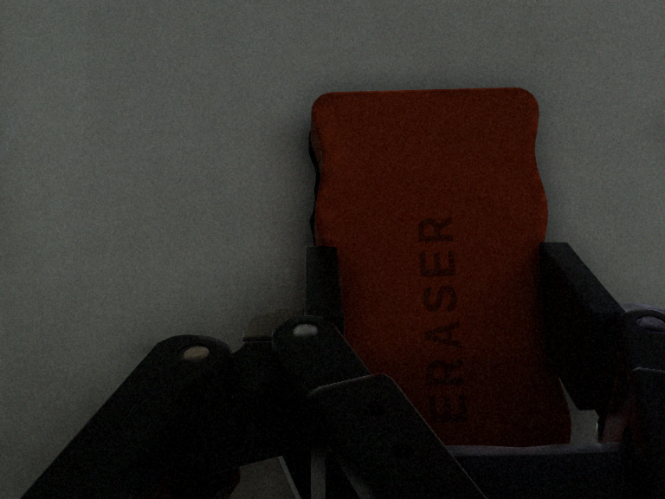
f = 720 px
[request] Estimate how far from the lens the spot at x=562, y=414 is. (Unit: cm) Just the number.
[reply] 15.9
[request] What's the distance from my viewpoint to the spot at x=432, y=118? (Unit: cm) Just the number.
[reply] 17.1
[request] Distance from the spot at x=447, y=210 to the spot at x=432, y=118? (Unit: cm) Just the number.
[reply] 2.3
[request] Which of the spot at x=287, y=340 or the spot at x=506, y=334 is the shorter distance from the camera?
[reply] spot at x=287, y=340
